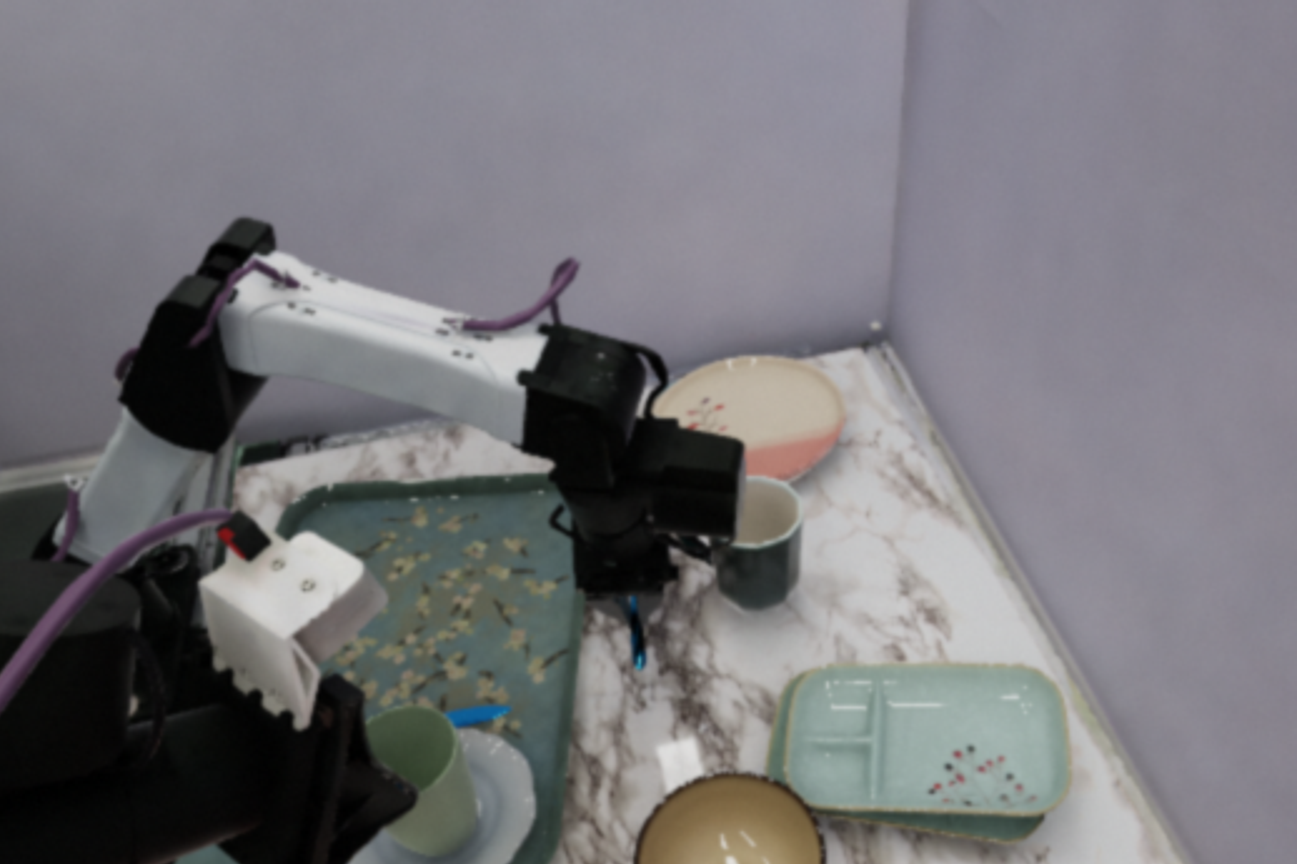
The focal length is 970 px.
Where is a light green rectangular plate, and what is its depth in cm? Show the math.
Location: (862, 730)
Edges: (786, 733), (1068, 741)
Span in pixels = √((1068 - 786)² + (741 - 733)²) = 282 px
Real span ≈ 21.7 cm
Distance = focal length · real span / span in pixels = 970 · 21.7 / 282 = 74.6 cm
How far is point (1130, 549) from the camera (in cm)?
72.9
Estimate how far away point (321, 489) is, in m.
0.983
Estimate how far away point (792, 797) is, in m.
0.696
